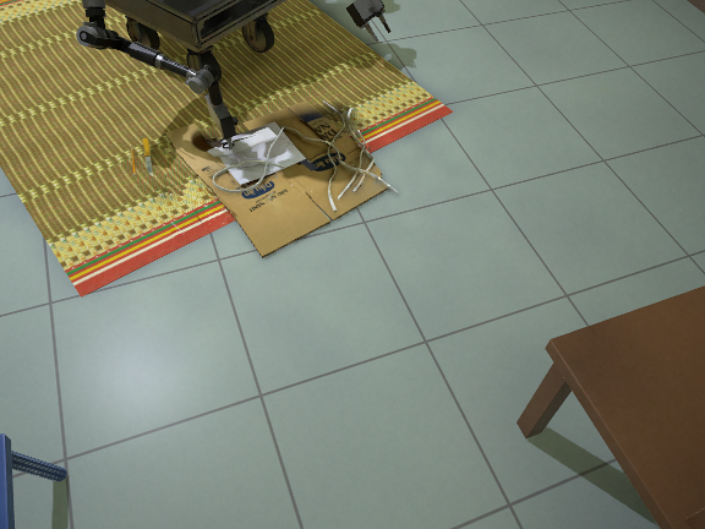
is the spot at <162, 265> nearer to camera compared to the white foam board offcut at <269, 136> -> yes
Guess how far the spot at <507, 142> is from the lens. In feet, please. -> 7.7 ft
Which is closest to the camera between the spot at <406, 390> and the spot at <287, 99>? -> the spot at <406, 390>
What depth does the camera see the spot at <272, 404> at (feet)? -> 5.4 ft
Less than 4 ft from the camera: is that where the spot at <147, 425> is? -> no
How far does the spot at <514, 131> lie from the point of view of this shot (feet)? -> 7.8 ft
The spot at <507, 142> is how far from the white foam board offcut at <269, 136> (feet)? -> 3.0 ft
